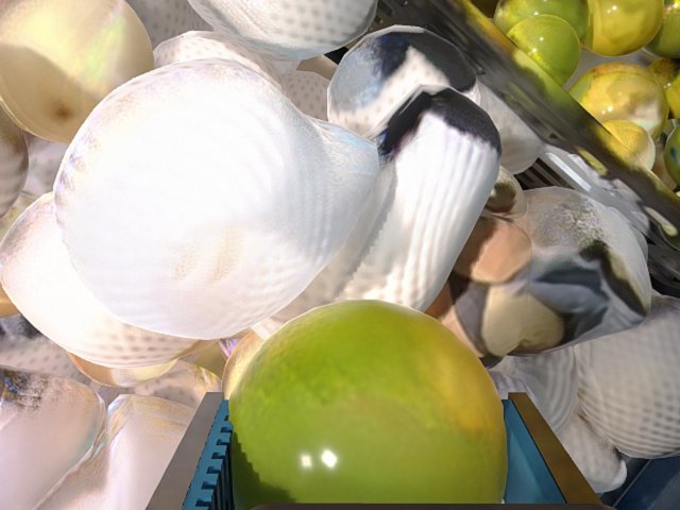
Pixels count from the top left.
A gripper closing on the white net-wrapped fruit located at column 186, row 224 needs an opening of about 0.09 meters.
